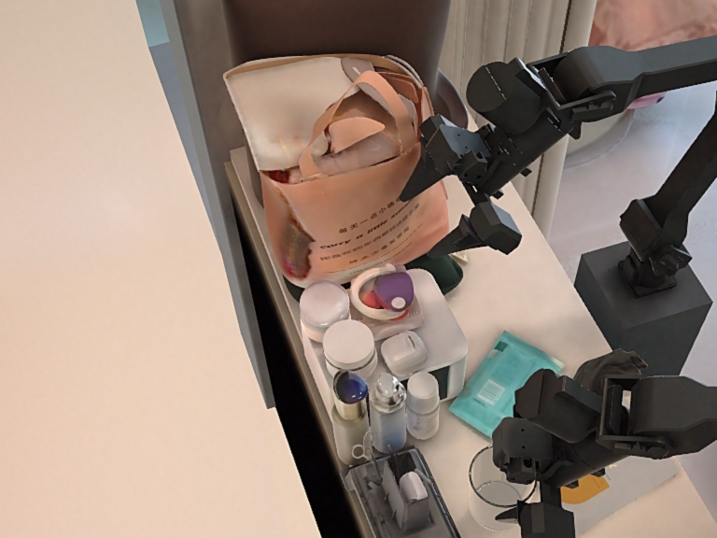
As seen in the photo, which lies farther from the camera: the spot at x=606, y=448 or the white bottle at x=423, y=421?
A. the spot at x=606, y=448
B. the white bottle at x=423, y=421
Answer:
B
As seen in the photo, which lies farther from the camera: the cosmetic bottle at x=382, y=419 or the spot at x=540, y=516?
A. the cosmetic bottle at x=382, y=419
B. the spot at x=540, y=516
Answer:
A
How far away does the purple rounded teardrop at x=397, y=299 sit from the point where this was shot?
A. 180 cm
B. 125 cm
Answer:
B
Estimate how far the purple rounded teardrop at x=397, y=299 lies from the small white case at x=408, y=359 in the physical scene.
A. 16 cm
B. 8 cm
C. 4 cm
Answer:
B
Please report the distance between the lens and the small white case at x=408, y=359.
A. 124 cm
B. 190 cm
Answer:
A
